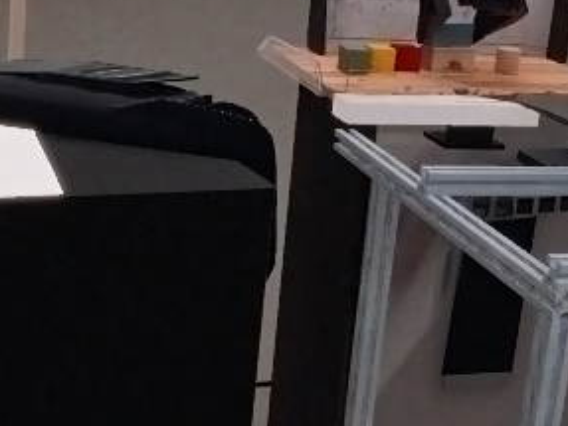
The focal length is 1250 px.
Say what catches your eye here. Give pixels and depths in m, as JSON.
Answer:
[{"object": "wooden arch block", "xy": [468, 58], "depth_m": 1.502}]

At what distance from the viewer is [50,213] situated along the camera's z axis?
3.458ft

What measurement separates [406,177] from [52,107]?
39.4 centimetres

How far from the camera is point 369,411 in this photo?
1166 mm

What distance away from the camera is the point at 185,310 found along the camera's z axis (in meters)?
1.139

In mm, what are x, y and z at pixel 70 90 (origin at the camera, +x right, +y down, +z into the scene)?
(-224, -128, 1300)

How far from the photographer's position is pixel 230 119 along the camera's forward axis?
1.232 m

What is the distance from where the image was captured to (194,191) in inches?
43.53

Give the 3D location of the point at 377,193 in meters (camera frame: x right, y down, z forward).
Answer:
(0.083, -0.018, 1.115)

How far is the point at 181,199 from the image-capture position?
1.102 metres

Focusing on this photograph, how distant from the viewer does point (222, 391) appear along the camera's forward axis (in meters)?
1.184

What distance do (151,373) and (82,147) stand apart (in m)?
0.232

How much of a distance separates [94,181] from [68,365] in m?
0.165

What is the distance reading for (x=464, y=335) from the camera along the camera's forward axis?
1478 millimetres

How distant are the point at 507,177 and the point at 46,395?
44.5 cm
